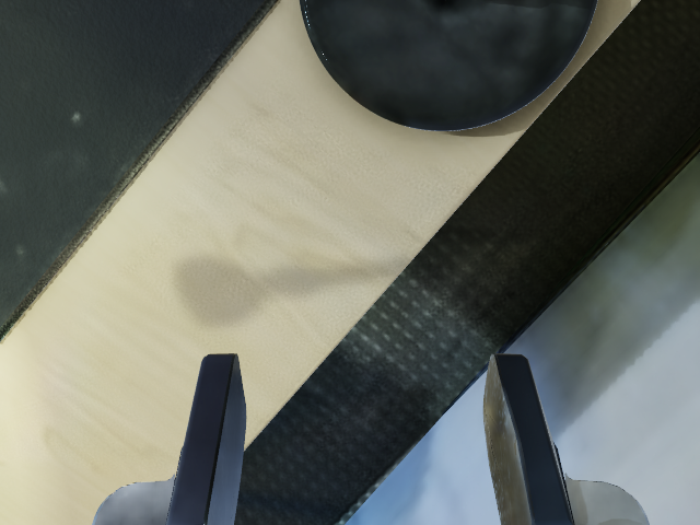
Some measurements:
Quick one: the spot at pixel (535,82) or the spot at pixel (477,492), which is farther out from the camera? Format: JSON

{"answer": "spot at pixel (477,492)"}

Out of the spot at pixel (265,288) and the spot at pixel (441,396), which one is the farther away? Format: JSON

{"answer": "spot at pixel (441,396)"}

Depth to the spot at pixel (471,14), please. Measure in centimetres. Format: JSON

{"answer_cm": 26.6}

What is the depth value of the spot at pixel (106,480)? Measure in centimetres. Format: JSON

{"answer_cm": 35.7}

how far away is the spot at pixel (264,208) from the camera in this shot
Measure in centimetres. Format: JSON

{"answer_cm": 31.5}

